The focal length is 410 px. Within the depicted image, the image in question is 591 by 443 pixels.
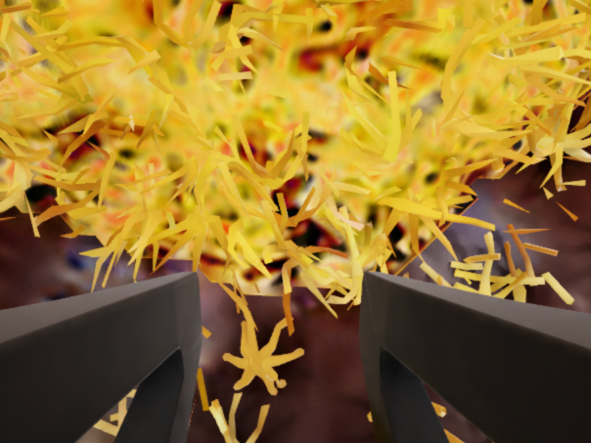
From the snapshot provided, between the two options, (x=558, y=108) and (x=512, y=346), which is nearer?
(x=512, y=346)

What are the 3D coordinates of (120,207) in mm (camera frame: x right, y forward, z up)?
(-46, 107, 4)

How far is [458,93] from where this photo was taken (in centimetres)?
9.2

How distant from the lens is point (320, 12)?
0.285 feet

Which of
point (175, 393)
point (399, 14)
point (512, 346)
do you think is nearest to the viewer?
point (512, 346)

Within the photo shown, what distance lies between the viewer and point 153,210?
0.341 ft

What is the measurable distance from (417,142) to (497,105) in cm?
1.9

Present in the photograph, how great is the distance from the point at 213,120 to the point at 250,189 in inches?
0.80

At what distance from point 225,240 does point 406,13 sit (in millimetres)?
66

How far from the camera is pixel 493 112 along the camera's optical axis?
9.2 cm

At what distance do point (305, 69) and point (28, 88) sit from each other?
0.07 meters

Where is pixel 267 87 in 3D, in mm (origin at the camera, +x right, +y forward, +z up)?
(-7, 98, 32)

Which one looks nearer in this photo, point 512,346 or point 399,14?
point 512,346

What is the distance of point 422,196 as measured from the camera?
104 mm

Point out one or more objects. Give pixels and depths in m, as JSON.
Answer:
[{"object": "tan-yellow floret", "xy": [264, 360], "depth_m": 0.096}]

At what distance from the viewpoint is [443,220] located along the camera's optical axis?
93 millimetres

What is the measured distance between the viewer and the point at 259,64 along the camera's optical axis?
0.314 feet

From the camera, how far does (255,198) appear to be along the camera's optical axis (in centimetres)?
10.7
